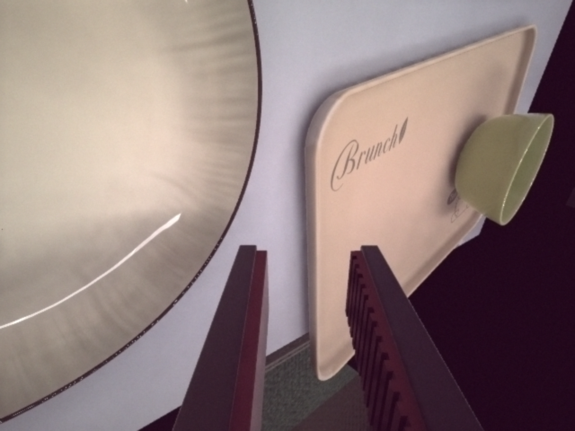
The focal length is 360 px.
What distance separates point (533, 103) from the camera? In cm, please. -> 118.9
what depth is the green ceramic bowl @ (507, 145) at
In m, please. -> 0.344
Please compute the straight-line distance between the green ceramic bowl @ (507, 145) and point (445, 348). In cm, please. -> 135.5
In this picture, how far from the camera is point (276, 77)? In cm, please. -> 17.5
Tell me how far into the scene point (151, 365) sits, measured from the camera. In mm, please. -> 187
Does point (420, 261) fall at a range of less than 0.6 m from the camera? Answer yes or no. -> Yes
